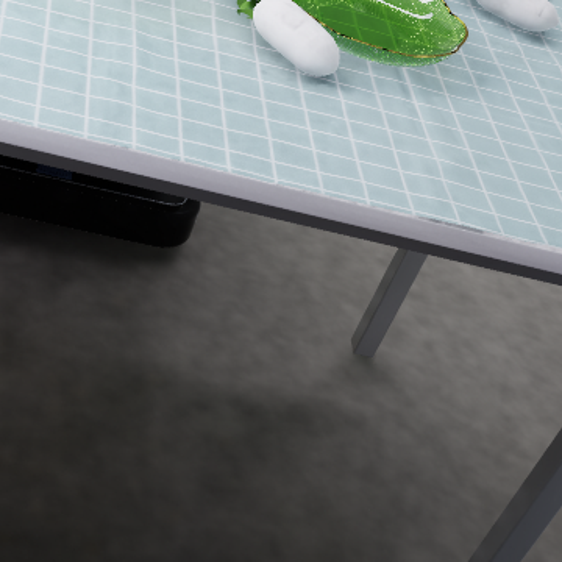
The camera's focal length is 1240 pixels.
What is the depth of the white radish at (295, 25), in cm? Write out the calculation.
Real size ≈ 5.3 cm
Opposite edges: (275, 48), (307, 12)
Size in the image = sqrt((307 - 275)^2 + (48 - 12)^2) = 48 px
Distance from the camera = focal length * real size / size in the image = 1240 * 5.3 / 48 = 136.9 cm
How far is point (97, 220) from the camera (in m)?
2.263
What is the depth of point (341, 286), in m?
2.426
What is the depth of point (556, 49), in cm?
165.6
